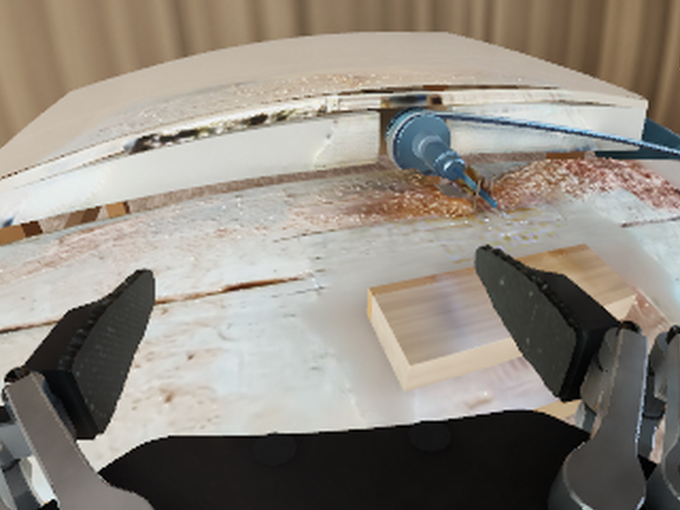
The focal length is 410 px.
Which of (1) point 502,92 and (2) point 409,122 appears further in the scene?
(1) point 502,92

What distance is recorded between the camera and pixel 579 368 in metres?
0.079

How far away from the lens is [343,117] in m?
0.590

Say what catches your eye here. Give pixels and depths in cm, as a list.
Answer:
- machine table [64,185]: 51.6 cm
- blue-grey pulley [428,132]: 57.4 cm

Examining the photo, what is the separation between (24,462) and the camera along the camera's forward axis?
59 millimetres

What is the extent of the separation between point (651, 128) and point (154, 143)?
124.4 cm

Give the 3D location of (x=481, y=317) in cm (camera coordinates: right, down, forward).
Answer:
(10.5, 4.4, 28.9)

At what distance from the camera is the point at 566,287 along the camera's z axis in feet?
0.302

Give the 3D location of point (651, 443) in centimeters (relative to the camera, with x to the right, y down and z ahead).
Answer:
(6.6, 3.6, 6.2)

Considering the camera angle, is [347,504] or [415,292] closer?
[347,504]

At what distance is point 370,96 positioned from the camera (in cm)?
58.1

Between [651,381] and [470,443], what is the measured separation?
0.053m

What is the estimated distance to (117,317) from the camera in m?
0.088

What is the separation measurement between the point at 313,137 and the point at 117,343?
1.786ft

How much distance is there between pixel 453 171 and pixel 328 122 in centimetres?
19.6

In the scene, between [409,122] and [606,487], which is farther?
[409,122]

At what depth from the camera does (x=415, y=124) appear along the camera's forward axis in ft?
1.880

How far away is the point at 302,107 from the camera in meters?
0.544
